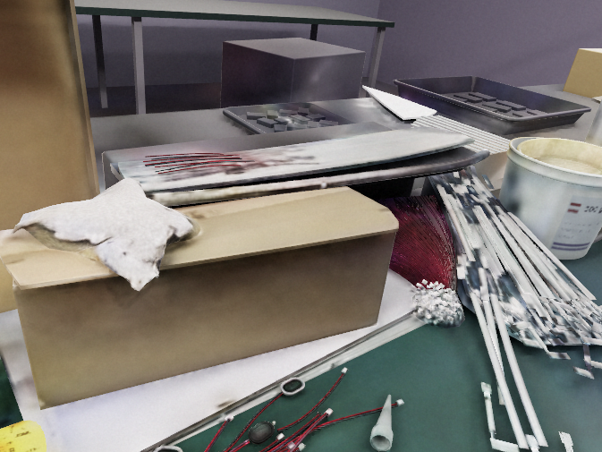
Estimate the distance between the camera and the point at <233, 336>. 32.1 centimetres.
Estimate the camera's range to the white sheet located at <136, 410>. 28.8 centimetres.
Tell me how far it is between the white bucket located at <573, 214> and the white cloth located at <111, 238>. 45.8 centimetres.
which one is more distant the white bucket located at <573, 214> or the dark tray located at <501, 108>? The dark tray.
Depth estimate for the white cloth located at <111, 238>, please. 25.3 centimetres.
